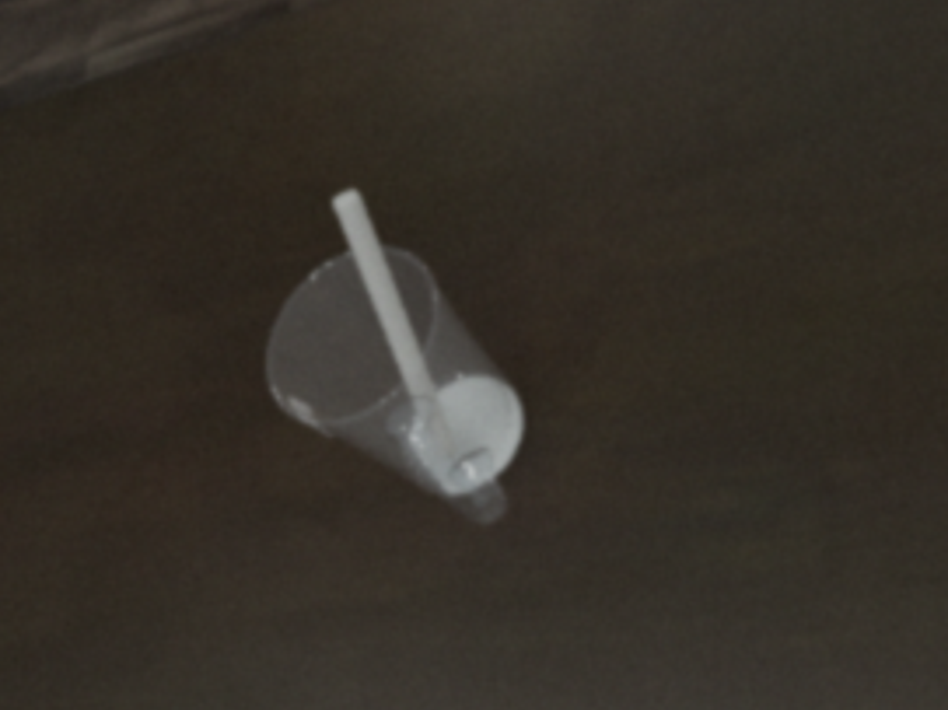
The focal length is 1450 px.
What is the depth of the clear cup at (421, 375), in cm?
63.8
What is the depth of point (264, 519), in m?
0.717
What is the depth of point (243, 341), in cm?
77.5
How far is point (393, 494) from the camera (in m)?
0.685
